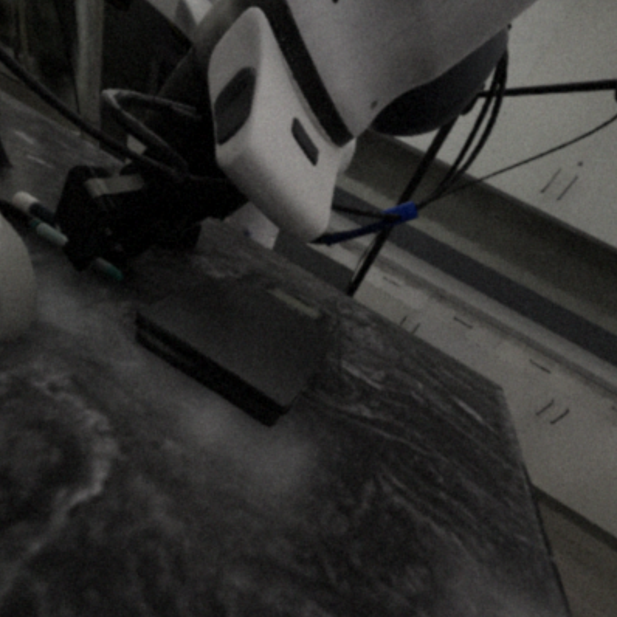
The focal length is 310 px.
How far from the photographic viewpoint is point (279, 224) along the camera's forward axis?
0.541ft

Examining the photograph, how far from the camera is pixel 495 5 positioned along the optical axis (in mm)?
155

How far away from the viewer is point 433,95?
0.841 ft

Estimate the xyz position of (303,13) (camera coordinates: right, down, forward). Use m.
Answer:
(-0.006, -0.114, 0.150)

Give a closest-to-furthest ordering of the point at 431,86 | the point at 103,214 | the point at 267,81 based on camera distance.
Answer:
the point at 267,81
the point at 103,214
the point at 431,86

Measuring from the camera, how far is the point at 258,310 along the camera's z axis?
0.276 meters

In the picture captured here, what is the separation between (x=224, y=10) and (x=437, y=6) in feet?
0.297

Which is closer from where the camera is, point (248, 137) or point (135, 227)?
point (248, 137)

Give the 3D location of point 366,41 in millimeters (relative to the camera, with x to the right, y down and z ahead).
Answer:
(20, -106, 157)

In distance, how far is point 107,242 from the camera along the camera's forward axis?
0.226 meters

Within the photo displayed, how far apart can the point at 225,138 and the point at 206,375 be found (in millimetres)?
134

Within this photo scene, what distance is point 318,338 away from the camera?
0.934 ft

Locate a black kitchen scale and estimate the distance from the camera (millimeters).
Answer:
(250,335), 236 millimeters

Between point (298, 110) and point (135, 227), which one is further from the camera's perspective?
point (135, 227)

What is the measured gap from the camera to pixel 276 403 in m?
0.188

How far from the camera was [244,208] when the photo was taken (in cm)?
60.9

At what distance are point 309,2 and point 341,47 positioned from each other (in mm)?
19

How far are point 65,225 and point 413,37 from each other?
0.697 ft
